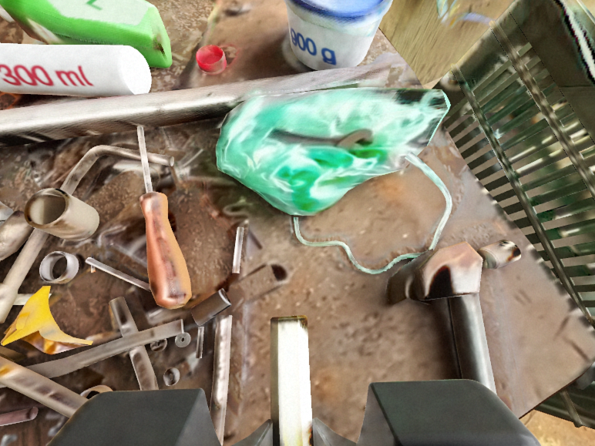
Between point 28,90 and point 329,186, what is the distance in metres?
0.343

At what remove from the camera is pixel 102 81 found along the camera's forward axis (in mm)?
252

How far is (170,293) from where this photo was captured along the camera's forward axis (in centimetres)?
19.6

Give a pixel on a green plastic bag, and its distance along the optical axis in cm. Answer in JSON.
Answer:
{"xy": [298, 162], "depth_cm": 23.6}

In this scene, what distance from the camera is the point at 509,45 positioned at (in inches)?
13.58

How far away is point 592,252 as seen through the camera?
1.010 ft

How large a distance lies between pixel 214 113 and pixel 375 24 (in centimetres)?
20.4

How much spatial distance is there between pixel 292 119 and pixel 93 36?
24.7 centimetres

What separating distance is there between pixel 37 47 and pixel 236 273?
1.012 feet

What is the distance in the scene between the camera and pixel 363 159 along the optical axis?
0.824 ft

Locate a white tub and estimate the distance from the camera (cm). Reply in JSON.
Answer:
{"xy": [332, 35], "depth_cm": 27.4}

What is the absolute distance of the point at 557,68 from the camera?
0.306 meters

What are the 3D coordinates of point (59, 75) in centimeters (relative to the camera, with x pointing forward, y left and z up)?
(24.7, 24.4, 15.3)

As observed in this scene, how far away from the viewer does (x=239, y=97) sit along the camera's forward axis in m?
0.274

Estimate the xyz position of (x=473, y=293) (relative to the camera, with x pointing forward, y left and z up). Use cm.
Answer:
(22.9, -15.1, -6.0)

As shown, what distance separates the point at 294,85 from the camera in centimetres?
28.3

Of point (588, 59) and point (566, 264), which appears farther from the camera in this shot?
point (566, 264)

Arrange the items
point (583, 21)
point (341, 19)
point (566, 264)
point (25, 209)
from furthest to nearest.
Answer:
1. point (566, 264)
2. point (583, 21)
3. point (341, 19)
4. point (25, 209)

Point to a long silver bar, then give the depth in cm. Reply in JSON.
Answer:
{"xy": [40, 121], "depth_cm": 23.8}

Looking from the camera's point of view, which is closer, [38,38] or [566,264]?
[38,38]
